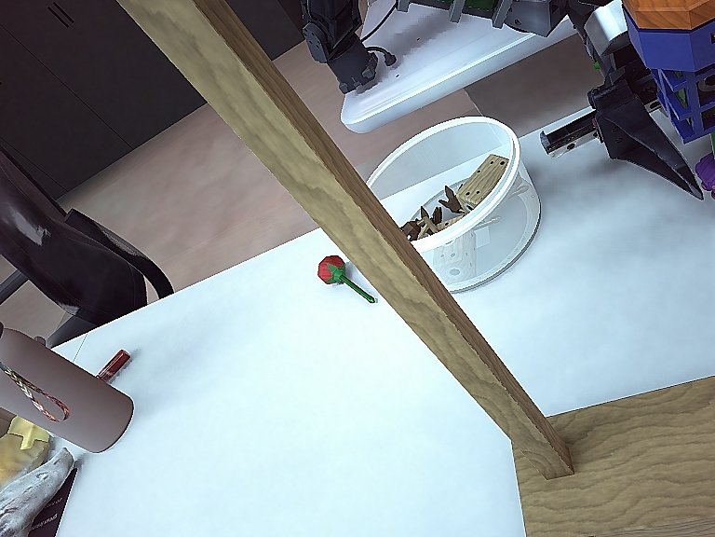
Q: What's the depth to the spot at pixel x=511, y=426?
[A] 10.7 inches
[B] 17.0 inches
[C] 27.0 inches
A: A
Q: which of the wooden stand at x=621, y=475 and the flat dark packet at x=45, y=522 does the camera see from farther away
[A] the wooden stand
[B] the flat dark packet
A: B
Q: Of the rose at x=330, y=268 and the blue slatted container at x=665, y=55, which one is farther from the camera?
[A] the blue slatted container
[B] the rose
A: B
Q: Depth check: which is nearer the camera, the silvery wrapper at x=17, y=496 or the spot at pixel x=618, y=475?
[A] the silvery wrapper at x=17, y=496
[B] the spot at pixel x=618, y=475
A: B
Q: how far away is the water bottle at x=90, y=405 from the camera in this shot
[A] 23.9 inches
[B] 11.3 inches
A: A
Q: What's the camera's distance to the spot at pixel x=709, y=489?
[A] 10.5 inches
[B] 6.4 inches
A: A
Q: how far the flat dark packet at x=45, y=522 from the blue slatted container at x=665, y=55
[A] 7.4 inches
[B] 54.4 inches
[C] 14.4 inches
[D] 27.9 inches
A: D
